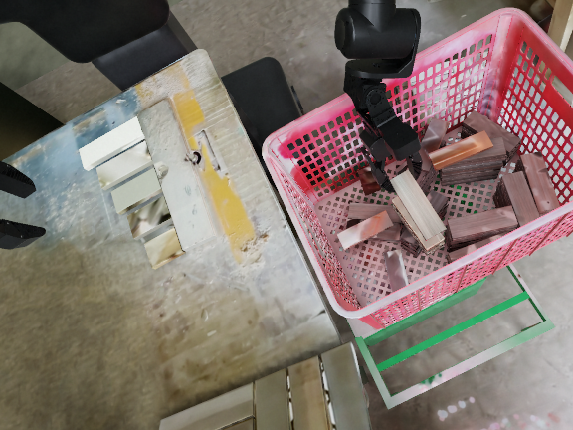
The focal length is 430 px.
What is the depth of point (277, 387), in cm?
57.5
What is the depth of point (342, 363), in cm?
56.3
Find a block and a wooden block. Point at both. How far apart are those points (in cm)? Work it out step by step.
Block: at (143, 219), depth ≈ 73.3 cm
Wooden block: at (481, 142), depth ≈ 103.7 cm
Gap in the image plane ≈ 71.7 cm
Depth gap = 103.7 - 73.3 = 30.4 cm
Distance = sqrt(gap in the image plane^2 + depth gap^2) = sqrt(71.7^2 + 30.4^2) = 77.9 cm
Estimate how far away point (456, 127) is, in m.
1.232
